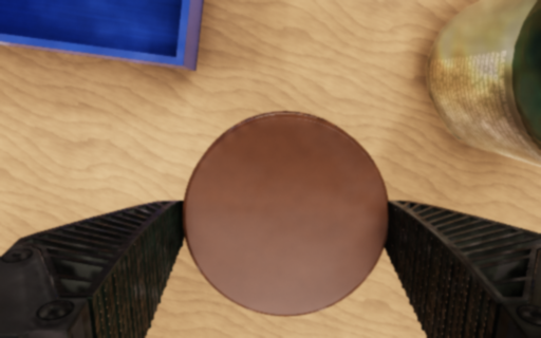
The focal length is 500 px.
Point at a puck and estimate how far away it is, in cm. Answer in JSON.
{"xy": [291, 198], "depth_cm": 14.1}
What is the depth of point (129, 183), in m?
0.233
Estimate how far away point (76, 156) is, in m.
0.231
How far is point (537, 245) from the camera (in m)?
0.109
